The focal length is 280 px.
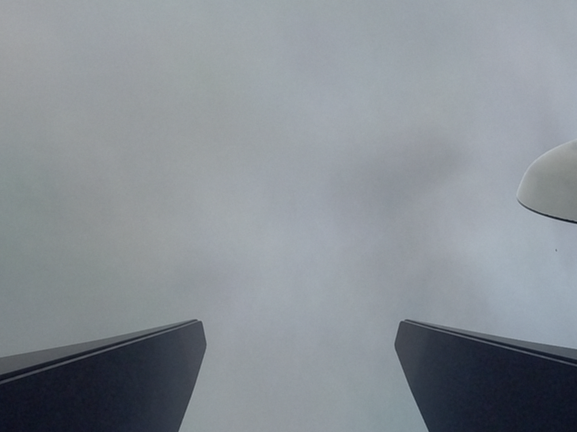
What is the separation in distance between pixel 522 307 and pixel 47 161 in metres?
0.455

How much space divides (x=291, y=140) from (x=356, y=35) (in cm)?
12.6

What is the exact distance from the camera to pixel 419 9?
0.295 m

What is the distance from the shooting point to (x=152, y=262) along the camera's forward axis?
0.468 feet

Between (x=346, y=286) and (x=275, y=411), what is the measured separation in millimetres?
90

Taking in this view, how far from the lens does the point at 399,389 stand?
0.711ft

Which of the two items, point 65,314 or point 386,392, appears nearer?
point 65,314

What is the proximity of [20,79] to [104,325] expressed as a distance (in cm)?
11.6

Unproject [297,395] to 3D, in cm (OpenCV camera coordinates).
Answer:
(0.6, 11.1, 17.4)

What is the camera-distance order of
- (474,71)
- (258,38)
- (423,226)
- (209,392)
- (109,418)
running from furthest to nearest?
(474,71) > (423,226) > (258,38) > (209,392) > (109,418)

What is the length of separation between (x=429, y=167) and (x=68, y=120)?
0.277 m

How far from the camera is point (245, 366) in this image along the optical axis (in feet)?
0.524

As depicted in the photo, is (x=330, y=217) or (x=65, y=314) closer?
(x=65, y=314)

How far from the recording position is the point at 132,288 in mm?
137

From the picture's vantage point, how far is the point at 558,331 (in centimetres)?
37.2

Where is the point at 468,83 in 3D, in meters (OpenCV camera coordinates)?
(0.211, -0.156, 0.329)

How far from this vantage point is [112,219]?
13.7cm

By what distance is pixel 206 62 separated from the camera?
0.558 feet

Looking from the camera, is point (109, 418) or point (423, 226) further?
point (423, 226)

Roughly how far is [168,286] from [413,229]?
0.202 m

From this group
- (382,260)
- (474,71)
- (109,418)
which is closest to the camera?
(109,418)

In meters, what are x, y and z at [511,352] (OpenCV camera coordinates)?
(0.034, 0.021, 0.043)

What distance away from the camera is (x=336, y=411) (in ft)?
0.611
